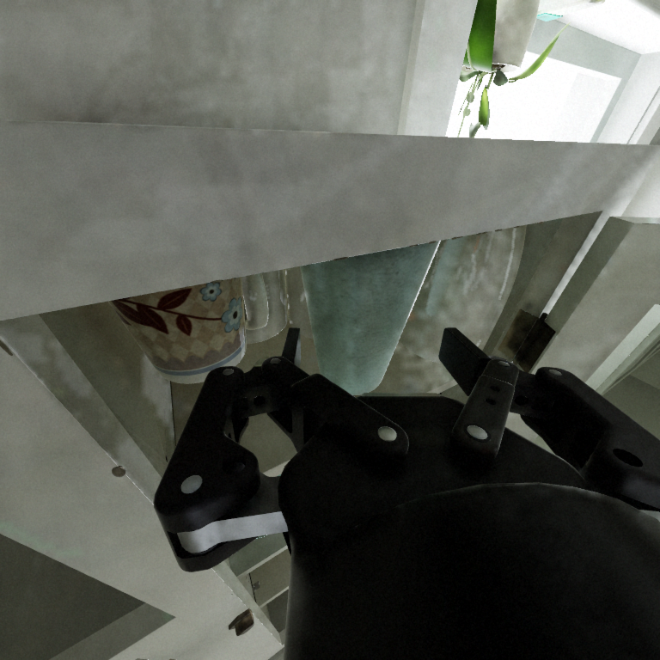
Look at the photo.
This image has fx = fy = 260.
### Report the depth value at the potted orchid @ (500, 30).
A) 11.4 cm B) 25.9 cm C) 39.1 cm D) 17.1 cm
C

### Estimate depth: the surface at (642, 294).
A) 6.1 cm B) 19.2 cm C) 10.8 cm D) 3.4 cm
B

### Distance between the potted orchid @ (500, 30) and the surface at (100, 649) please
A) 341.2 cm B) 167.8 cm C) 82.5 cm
C

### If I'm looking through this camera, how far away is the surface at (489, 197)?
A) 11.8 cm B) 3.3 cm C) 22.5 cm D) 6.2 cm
A

